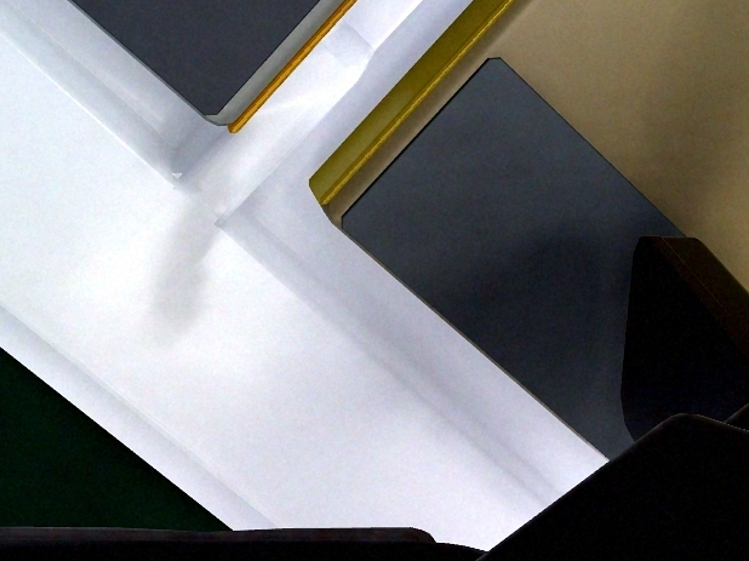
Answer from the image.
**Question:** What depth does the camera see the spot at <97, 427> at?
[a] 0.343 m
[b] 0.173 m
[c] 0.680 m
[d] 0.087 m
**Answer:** b

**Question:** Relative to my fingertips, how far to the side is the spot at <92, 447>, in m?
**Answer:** Left 0.020 m

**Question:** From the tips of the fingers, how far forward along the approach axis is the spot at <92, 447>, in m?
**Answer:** 0.005 m

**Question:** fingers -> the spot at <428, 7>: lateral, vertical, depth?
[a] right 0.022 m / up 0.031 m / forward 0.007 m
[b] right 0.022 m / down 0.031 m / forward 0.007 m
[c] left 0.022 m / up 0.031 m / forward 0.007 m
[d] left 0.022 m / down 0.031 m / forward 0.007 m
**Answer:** a

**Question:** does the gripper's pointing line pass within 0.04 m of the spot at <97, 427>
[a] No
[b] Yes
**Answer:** b

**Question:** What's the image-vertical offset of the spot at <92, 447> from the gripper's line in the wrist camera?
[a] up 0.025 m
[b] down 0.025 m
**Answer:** b

